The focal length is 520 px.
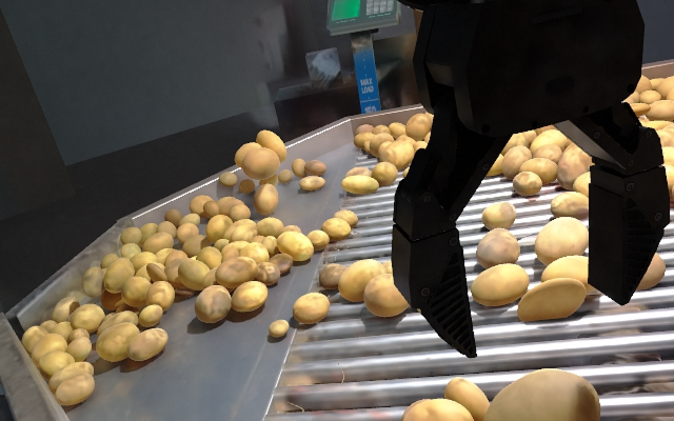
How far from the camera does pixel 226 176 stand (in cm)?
99.5

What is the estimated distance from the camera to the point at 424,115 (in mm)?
1037

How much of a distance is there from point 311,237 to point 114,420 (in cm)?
31.0

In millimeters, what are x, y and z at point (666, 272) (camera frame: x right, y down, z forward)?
(310, 58, 493)

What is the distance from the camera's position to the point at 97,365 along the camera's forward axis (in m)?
0.582

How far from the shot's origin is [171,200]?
97.5 cm

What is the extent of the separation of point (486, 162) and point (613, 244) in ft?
0.327

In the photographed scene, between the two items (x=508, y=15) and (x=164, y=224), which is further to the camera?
(x=164, y=224)

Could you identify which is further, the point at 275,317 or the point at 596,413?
the point at 275,317

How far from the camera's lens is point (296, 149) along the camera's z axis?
1.089 m

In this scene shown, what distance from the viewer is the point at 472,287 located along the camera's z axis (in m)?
0.506

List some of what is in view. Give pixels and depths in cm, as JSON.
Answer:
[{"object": "round potato", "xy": [315, 312], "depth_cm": 53.6}, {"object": "brown potato", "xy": [498, 252], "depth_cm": 54.2}]

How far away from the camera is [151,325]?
0.623 meters

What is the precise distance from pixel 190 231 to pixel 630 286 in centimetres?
69.6

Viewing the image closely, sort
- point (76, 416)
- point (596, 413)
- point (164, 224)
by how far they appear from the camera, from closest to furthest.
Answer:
point (596, 413) < point (76, 416) < point (164, 224)

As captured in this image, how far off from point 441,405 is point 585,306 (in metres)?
0.209

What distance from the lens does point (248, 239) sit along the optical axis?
726mm

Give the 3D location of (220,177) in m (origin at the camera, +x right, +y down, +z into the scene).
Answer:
(-0.222, -0.063, 0.997)
